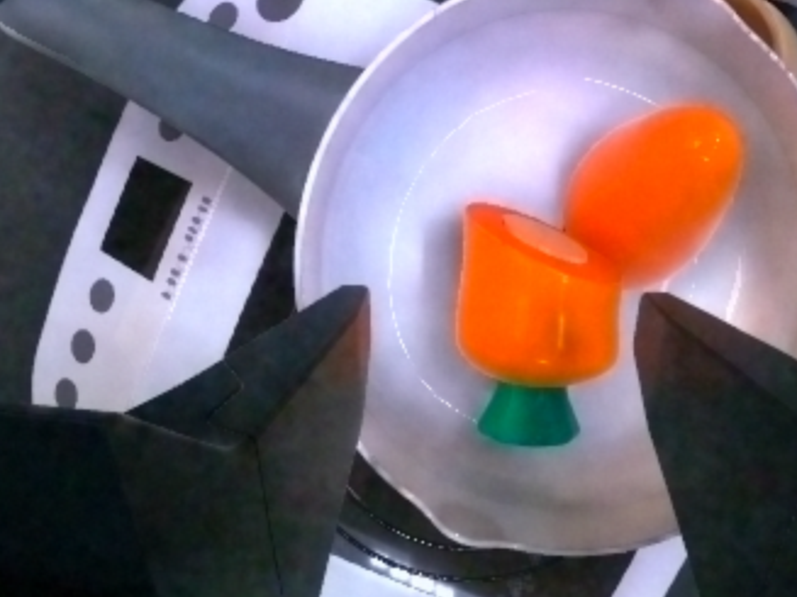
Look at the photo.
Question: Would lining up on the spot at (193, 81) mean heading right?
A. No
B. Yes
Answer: A

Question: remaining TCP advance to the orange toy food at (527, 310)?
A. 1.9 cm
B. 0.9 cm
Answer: A

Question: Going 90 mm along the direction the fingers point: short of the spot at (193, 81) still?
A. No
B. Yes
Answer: A

